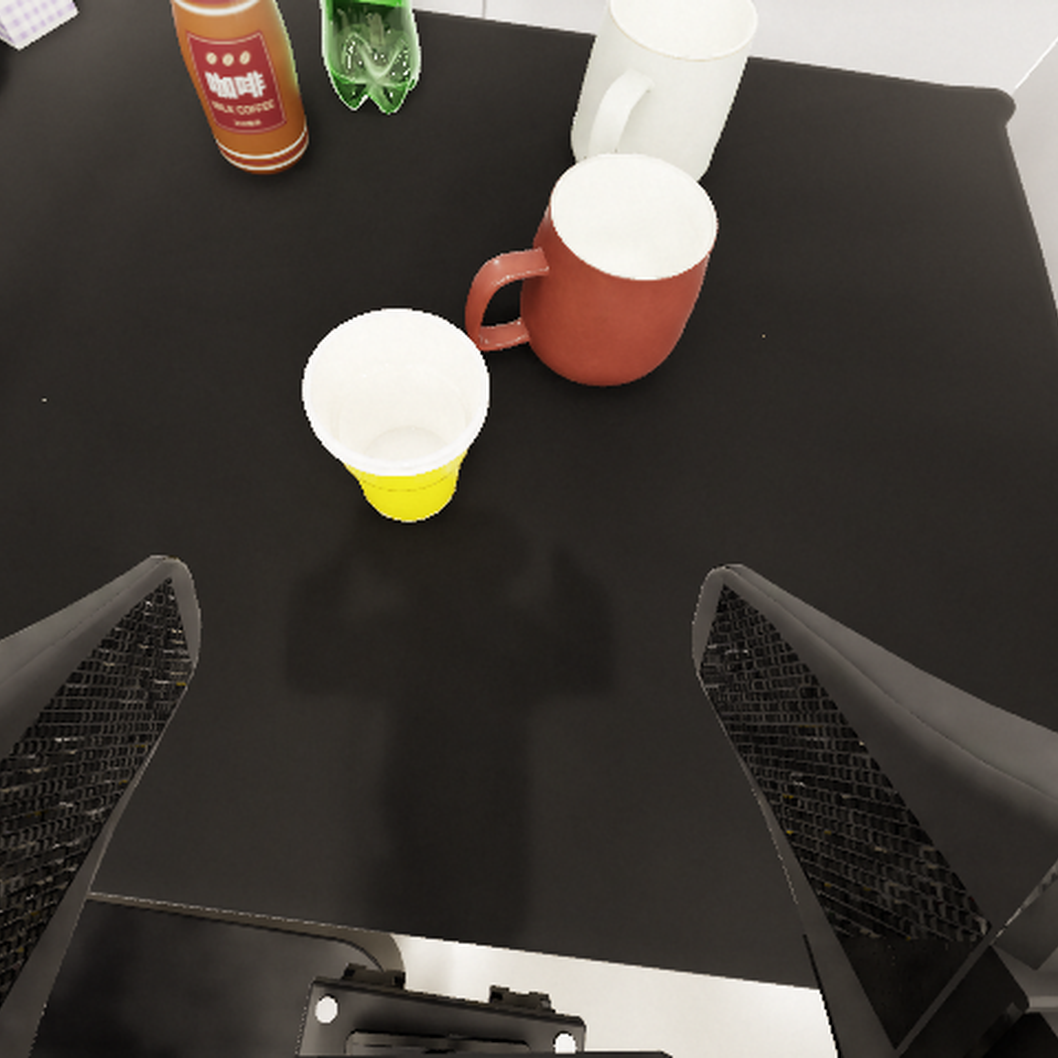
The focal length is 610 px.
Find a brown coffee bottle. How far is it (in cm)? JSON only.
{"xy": [256, 73], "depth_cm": 33.7}
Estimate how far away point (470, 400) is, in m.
0.273
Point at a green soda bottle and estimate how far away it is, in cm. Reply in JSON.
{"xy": [373, 58], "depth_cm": 38.6}
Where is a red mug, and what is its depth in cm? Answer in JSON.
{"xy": [649, 252], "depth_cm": 35.1}
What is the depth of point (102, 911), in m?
0.721
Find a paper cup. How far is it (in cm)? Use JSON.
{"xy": [389, 408], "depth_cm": 31.0}
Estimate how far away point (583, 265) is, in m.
0.277
